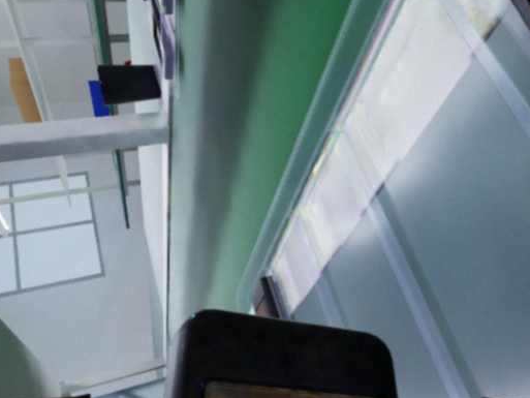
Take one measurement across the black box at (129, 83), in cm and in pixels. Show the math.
Real size ≈ 6.3 cm
Edge pixels: (127, 65), (132, 102)
Size in pixels = √((132 - 127)² + (102 - 65)²) = 37 px
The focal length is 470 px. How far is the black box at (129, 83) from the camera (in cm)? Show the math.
Depth = focal length · real size / size in pixels = 470 · 6.3 / 37 = 80.0 cm
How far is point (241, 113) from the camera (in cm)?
44.8
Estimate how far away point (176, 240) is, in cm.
111.7
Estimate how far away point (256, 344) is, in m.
0.10
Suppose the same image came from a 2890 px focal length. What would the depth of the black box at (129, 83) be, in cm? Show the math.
Depth = focal length · real size / size in pixels = 2890 · 6.3 / 37 = 492.1 cm
